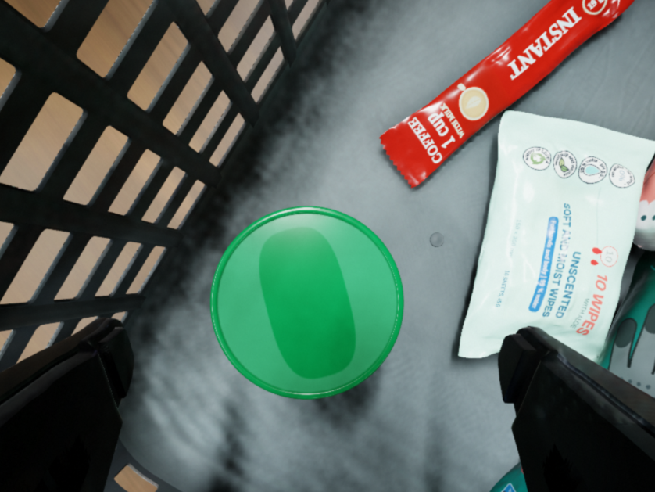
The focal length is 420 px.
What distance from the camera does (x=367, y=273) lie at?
143 millimetres

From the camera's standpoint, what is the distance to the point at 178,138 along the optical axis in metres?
0.162

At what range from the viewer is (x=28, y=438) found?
6.7cm

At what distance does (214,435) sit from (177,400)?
28mm

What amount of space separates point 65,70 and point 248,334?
0.089 m

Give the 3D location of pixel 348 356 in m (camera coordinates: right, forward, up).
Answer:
(0.007, 0.142, -0.038)

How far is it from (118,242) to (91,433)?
3.68 inches

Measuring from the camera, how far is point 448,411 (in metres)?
0.227

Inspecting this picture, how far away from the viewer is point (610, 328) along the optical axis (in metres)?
0.224

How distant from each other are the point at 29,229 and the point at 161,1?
73 mm

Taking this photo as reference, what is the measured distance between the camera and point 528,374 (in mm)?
97

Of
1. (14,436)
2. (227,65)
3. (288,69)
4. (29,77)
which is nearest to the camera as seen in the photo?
(14,436)

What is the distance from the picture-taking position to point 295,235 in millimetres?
143

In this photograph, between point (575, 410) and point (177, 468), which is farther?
point (177, 468)

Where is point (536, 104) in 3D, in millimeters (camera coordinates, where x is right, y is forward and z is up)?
(115, 232, 77)

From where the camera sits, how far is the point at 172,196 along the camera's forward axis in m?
0.183

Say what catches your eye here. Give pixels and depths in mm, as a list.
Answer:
- red package (517, 64): 218 mm
